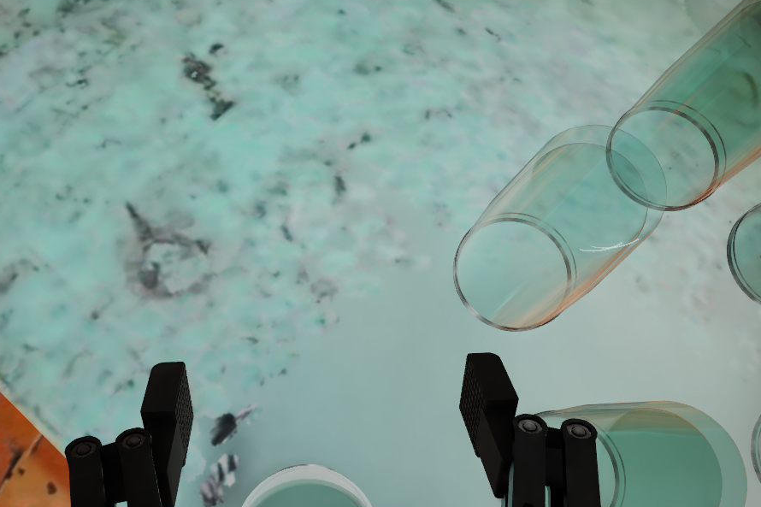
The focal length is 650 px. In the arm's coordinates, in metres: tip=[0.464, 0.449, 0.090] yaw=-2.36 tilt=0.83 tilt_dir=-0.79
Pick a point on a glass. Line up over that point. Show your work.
Glass: at (557, 197)
Going straight down, the gripper lands at: (317, 433)
Gap right in the picture: about 0.091 m
Gap up in the picture: about 0.077 m
Picture right, in the arm's axes = (cos(yaw), sin(yaw)) = (cos(-2.36), sin(-2.36)) = (-0.710, -0.704)
Picture up, in the arm's axes = (-sin(yaw), cos(yaw)) = (0.704, -0.710)
Move = gap right * picture right + gap up * picture up = 0.091 * (-0.710, -0.704) + 0.077 * (0.704, -0.710) = (-0.010, -0.119) m
Target = tip + move = (0.464, 0.449) + (-0.010, -0.119) = (0.454, 0.330) m
Distance to move = sqrt((-0.010)^2 + (-0.119)^2) = 0.119 m
Already lined up (within 0.02 m)? 0.119 >= 0.02, so no
